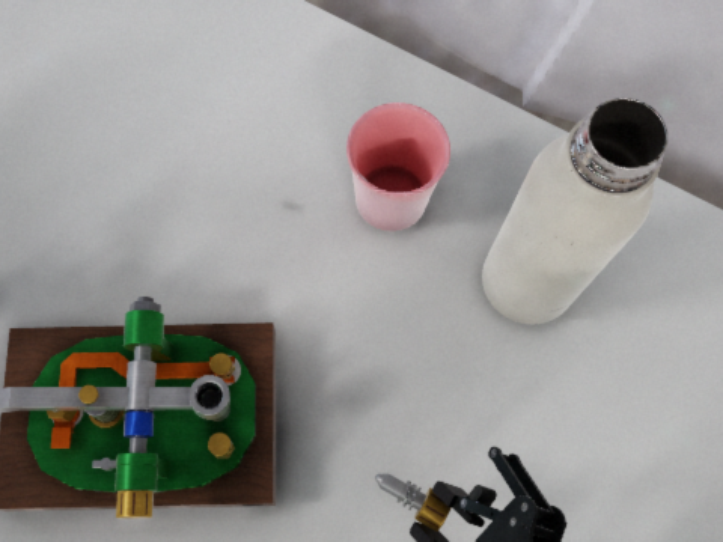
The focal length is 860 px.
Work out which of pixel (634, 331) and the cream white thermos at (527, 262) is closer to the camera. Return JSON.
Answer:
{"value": "cream white thermos at (527, 262)"}
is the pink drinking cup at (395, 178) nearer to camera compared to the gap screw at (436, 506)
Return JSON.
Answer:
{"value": false}
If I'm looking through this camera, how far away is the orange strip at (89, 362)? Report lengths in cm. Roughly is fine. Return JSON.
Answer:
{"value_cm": 55}
